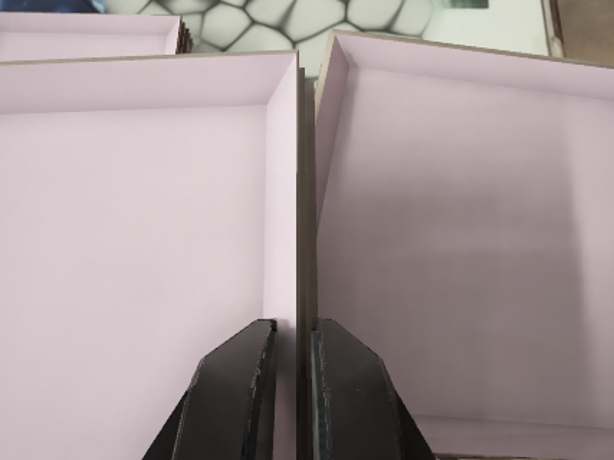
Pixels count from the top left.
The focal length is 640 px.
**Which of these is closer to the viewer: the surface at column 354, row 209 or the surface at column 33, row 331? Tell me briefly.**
The surface at column 33, row 331 is closer.

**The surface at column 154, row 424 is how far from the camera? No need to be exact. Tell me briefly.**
Roughly 0.10 meters.

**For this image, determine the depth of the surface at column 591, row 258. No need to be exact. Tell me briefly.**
I'd estimate 0.16 meters.

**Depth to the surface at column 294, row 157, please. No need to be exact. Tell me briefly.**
Maybe 0.11 meters.

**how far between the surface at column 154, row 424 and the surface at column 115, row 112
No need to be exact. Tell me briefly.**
Roughly 0.06 meters.

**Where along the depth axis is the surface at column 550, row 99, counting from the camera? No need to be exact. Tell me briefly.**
That's 0.18 meters.

